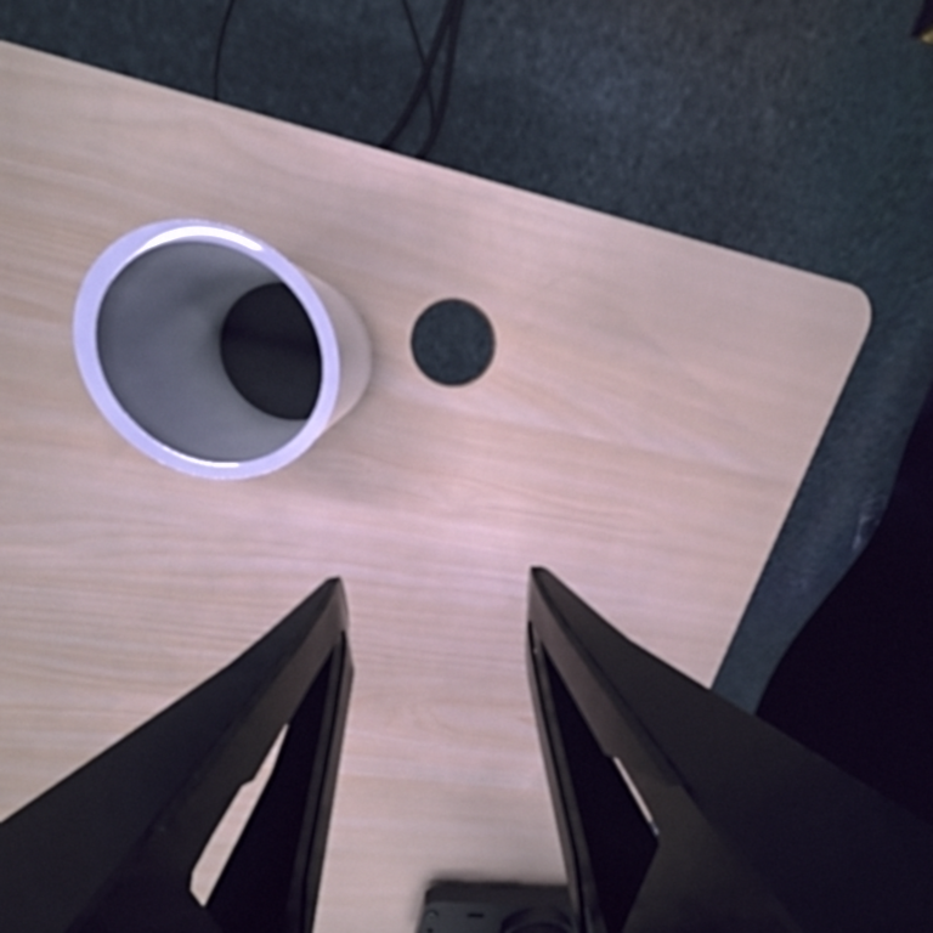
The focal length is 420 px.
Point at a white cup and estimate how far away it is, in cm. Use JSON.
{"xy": [191, 304], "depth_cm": 18.4}
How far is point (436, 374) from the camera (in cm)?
84.0
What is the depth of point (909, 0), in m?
0.73
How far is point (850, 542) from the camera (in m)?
1.03
